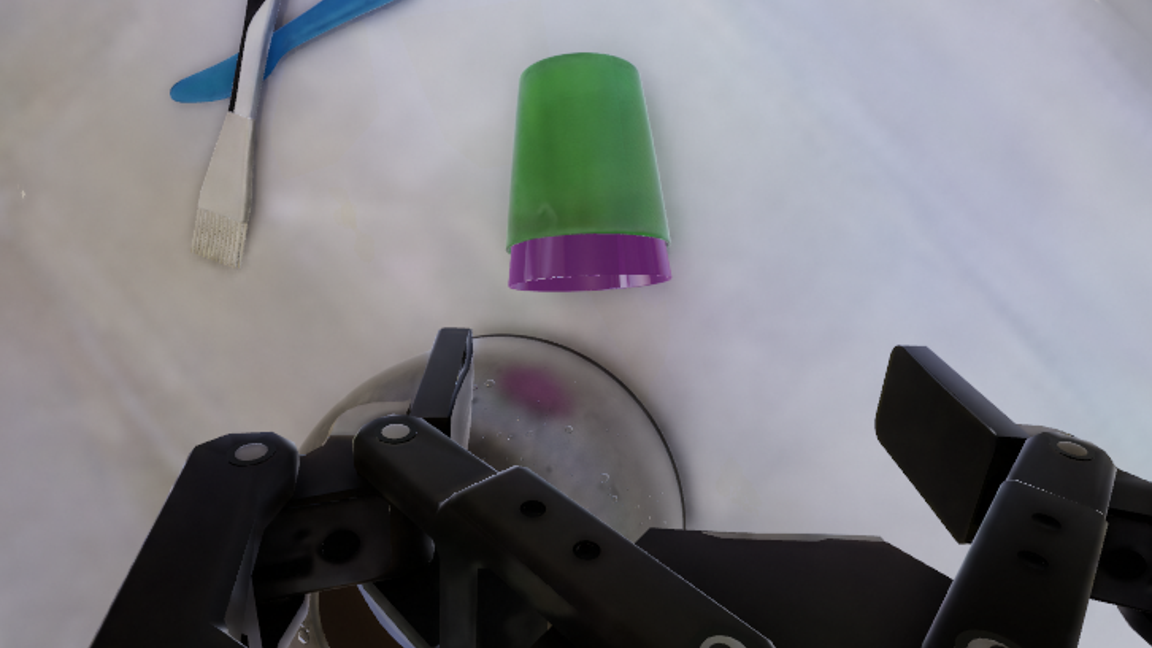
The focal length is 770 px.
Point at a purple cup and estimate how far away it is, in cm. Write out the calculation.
Pixel: (559, 272)
Opposite edges: (509, 266), (667, 257)
Span in pixels = √((667 − 509)² + (266 − 257)²) = 158 px
Actual span ≈ 7.1 cm
Depth = focal length × actual span / span in pixels = 770 × 7.1 / 158 = 34.6 cm
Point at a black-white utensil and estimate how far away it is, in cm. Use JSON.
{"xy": [218, 207], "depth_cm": 44.2}
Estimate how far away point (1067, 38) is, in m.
0.203
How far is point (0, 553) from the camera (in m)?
0.366
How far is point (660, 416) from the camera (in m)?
0.397
